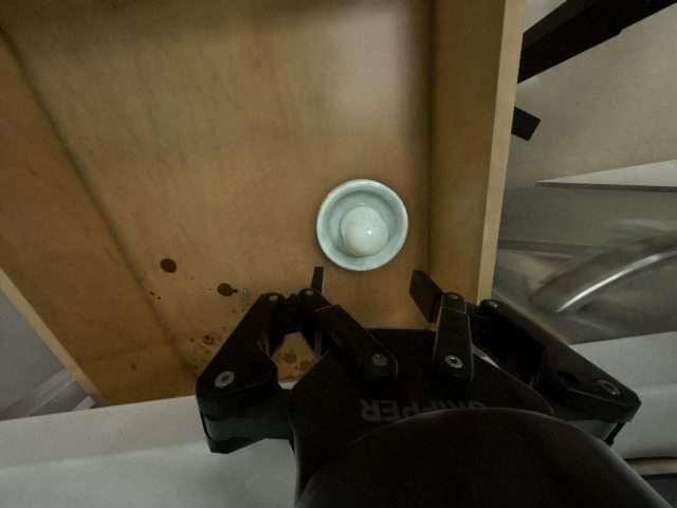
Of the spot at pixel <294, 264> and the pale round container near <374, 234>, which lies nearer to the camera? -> the pale round container near <374, 234>
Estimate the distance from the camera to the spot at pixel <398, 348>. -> 8.3 centimeters
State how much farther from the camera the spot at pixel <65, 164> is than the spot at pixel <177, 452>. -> 8.1 centimeters
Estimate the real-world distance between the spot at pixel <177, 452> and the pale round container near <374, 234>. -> 19.8 centimeters
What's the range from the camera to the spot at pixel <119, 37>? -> 18.4 centimeters
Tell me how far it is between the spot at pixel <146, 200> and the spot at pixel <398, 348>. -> 29.5 centimeters
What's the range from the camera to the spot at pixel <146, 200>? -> 23.2 centimeters
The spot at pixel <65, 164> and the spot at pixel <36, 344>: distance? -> 19.5 centimeters
